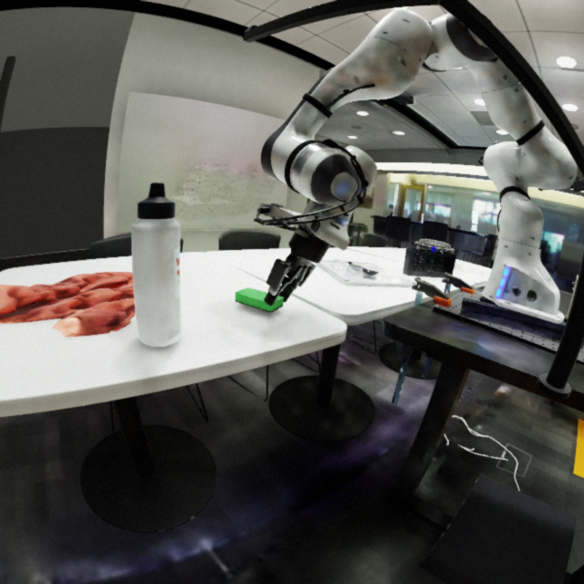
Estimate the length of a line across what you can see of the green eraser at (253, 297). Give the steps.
True size: about 11.1 cm
Opposite edges: (235, 292), (282, 306)
Size in pixels = sqrt((282 - 235)^2 + (306 - 292)^2) = 49 px
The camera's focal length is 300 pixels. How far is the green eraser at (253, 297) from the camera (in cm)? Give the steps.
Distance from the camera = focal length * true size / size in pixels = 300 * 11.1 / 49 = 68.0 cm
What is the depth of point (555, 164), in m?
0.39
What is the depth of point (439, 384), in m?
0.70
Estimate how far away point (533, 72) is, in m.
0.14
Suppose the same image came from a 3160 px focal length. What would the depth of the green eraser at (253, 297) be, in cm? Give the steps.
Distance from the camera = focal length * true size / size in pixels = 3160 * 11.1 / 49 = 715.8 cm
